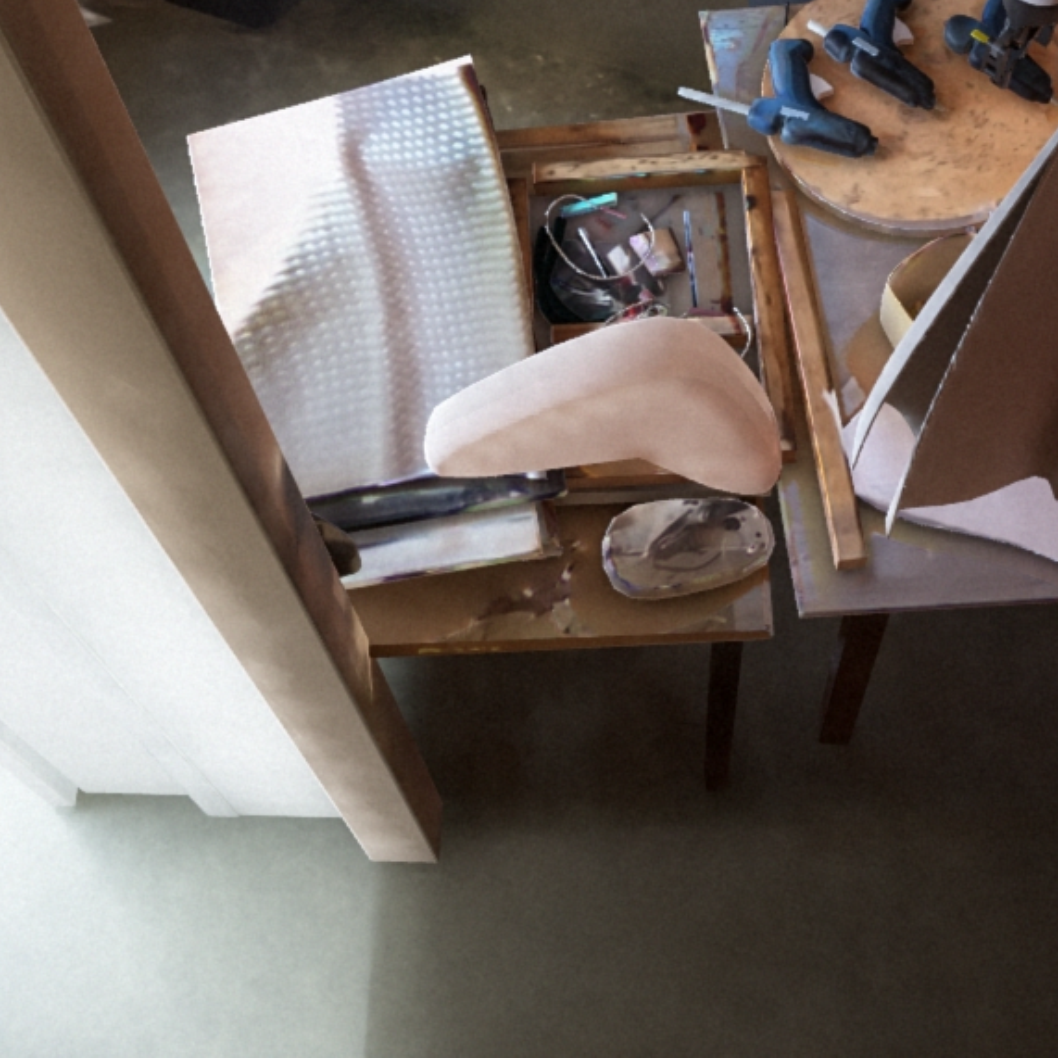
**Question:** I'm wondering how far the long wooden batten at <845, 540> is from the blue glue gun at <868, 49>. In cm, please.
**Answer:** 61cm

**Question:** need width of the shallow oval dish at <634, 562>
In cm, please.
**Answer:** 10cm

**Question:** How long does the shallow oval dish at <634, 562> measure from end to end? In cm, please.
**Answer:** 18cm

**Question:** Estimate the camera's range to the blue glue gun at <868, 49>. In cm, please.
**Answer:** 226cm

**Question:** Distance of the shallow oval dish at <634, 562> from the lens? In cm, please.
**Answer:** 206cm

